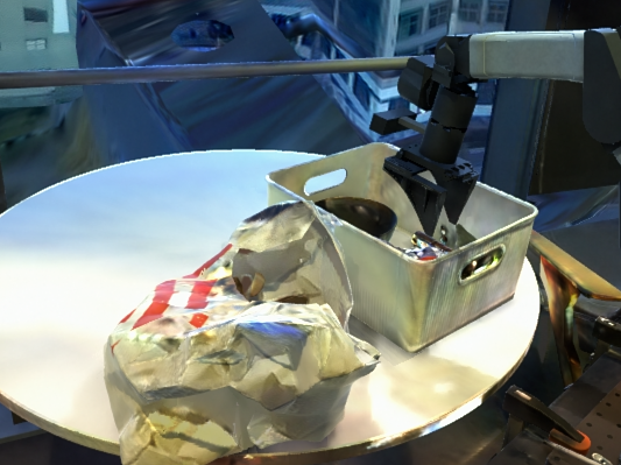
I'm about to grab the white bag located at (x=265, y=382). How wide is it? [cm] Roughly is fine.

approximately 32 centimetres

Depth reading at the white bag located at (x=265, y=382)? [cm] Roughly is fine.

approximately 74 centimetres

